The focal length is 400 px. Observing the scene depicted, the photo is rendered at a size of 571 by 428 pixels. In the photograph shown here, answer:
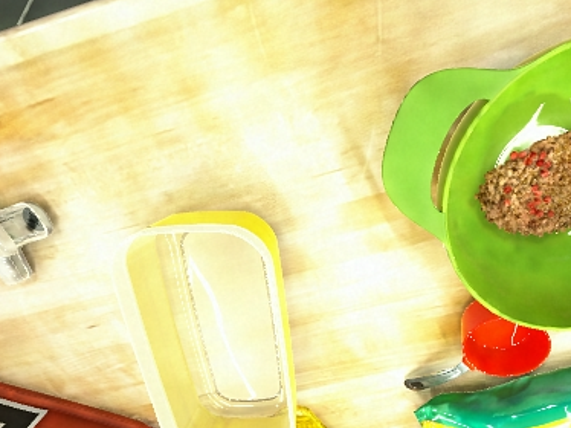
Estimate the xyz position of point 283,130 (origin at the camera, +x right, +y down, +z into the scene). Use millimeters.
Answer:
(2, -61, 320)

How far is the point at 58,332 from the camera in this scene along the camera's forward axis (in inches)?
16.24

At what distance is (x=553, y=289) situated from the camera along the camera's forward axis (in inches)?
10.80

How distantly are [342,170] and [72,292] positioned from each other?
27.1cm

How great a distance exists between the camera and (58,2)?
1.30 meters

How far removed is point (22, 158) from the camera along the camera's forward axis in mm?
360

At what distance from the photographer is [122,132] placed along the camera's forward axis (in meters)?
0.34

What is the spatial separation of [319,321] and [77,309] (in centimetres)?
22.5

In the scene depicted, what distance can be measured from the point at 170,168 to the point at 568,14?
312mm

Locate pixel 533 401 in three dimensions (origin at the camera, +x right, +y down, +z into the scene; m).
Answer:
(0.235, 0.177, 0.319)

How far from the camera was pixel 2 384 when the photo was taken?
0.44 metres

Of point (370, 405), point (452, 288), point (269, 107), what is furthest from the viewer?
point (370, 405)

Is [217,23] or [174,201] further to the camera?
[174,201]

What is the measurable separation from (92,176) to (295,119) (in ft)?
0.56

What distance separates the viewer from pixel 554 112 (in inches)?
10.77

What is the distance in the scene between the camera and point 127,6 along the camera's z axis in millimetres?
313

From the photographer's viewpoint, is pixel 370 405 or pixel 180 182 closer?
pixel 180 182
